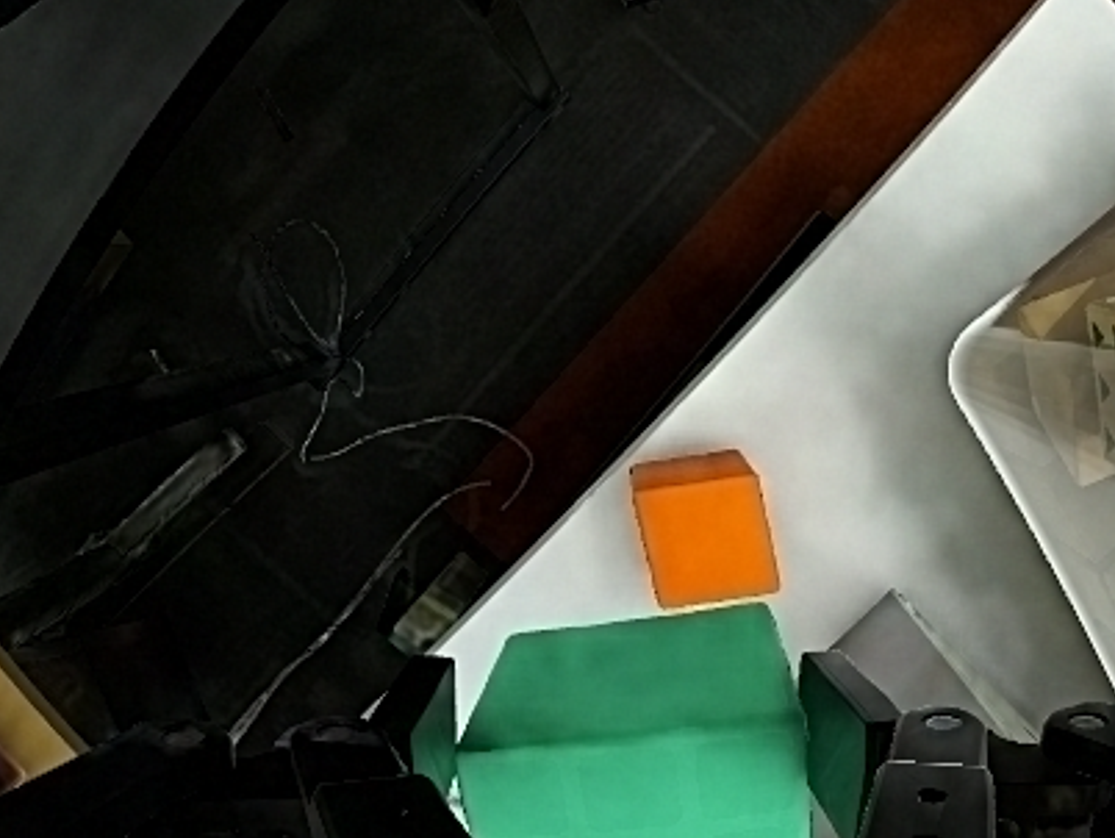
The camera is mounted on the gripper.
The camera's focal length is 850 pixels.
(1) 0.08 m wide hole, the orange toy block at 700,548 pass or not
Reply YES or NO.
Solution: YES
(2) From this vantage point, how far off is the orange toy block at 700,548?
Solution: 0.356 m
